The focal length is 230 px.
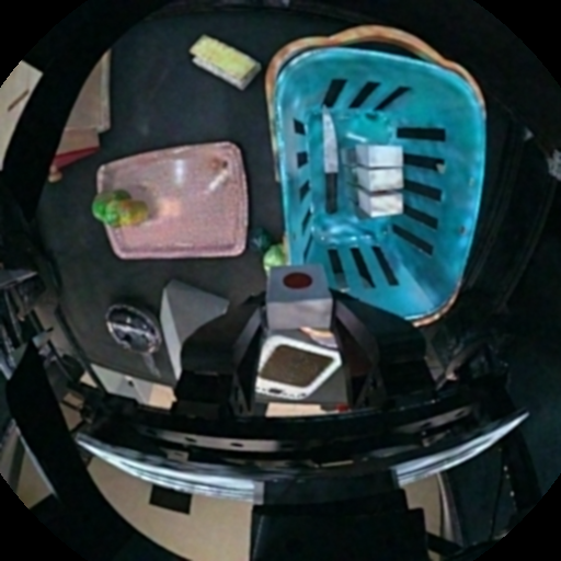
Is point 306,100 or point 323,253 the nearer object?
point 306,100

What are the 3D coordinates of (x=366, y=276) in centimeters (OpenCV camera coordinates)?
(13.3, -0.6, 34.5)

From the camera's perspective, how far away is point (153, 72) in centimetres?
18.1

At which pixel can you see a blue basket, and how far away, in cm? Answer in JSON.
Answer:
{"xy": [458, 94], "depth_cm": 11.1}

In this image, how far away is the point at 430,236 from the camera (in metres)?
0.222

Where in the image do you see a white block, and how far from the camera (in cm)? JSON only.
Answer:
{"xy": [302, 307], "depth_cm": 12.3}

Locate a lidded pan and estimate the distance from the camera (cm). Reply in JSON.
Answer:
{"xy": [135, 323], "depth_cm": 34.4}

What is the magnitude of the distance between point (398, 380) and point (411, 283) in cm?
21.8

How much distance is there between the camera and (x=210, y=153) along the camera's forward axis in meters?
0.245

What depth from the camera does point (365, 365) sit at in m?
0.104

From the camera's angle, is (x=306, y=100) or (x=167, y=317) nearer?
(x=306, y=100)

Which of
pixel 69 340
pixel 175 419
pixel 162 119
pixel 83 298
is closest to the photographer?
pixel 175 419

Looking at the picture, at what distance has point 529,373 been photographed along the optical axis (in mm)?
276

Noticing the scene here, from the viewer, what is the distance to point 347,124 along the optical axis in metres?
0.227

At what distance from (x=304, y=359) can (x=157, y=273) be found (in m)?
0.289

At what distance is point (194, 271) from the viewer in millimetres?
339

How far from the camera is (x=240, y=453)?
70 millimetres

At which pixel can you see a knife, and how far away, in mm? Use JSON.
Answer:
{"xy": [329, 145], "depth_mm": 234}

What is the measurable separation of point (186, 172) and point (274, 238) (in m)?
0.146

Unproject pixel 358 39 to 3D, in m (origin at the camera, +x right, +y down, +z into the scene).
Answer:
(0.055, -0.168, 0.095)

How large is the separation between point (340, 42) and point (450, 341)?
452mm
